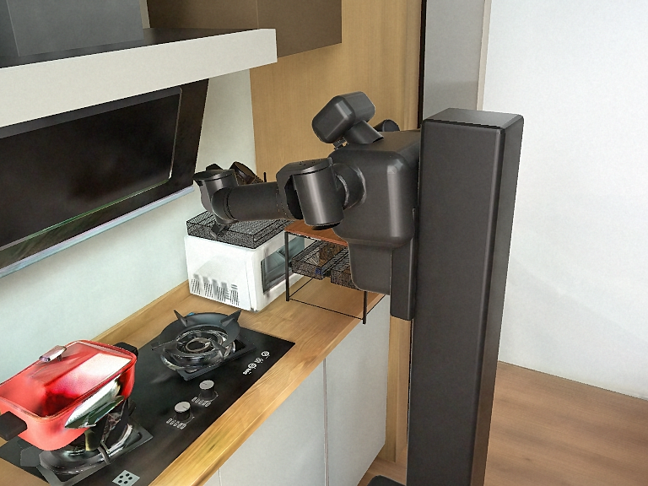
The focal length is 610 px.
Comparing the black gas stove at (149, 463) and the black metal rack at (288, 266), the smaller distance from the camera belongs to the black gas stove.
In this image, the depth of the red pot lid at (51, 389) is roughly 1.33 m.
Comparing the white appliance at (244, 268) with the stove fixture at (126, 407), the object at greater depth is the white appliance.
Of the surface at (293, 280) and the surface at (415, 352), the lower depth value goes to the surface at (415, 352).
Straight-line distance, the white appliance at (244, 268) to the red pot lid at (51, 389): 0.74 m.
